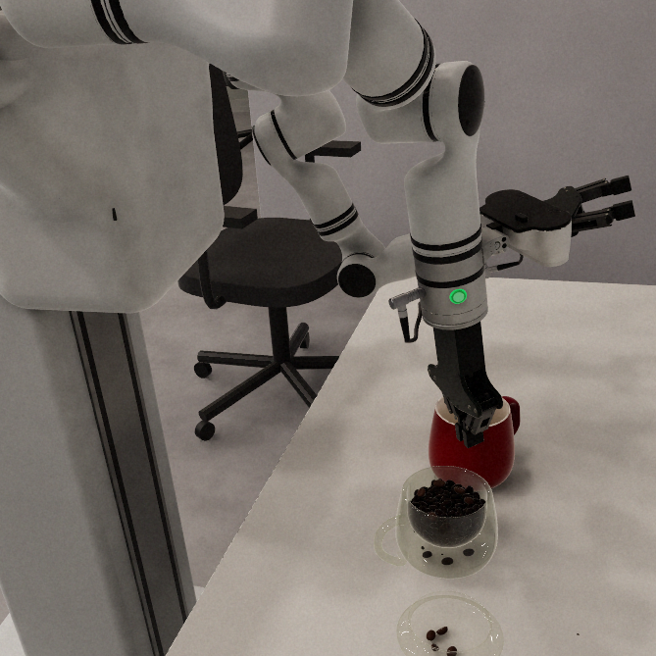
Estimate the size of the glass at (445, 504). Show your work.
True size ≈ 11.1 cm
Edges: (425, 574), (457, 466)
Size in pixels = √((457 - 425)² + (574 - 466)²) = 113 px
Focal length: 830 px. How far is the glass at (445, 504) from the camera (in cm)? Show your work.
Depth = focal length × true size / size in pixels = 830 × 11.1 / 113 = 81.5 cm
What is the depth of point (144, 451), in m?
1.07
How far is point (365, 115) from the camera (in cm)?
62.2
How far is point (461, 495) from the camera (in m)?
0.81
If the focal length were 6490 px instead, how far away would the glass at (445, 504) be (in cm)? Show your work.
Depth = focal length × true size / size in pixels = 6490 × 11.1 / 113 = 637.5 cm
